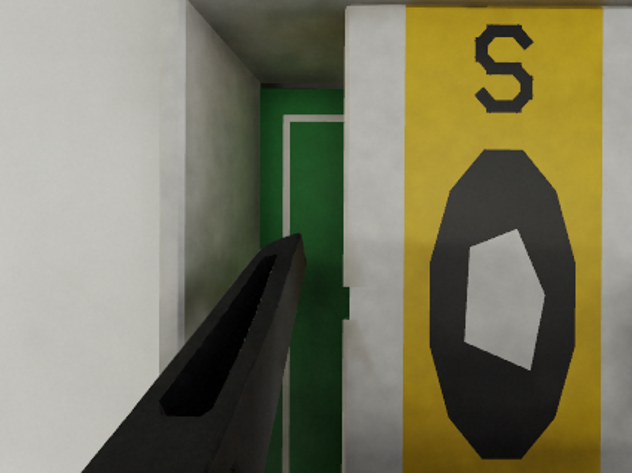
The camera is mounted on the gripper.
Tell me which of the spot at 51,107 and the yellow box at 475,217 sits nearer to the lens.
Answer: yellow box at 475,217
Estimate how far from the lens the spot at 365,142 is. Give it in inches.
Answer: 4.5
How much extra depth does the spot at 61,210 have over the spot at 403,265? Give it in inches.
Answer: 3.5
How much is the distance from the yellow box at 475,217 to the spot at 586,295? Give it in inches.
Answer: 1.1
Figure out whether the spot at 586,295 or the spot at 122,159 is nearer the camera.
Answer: spot at 586,295
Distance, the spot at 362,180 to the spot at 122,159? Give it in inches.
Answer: 4.3
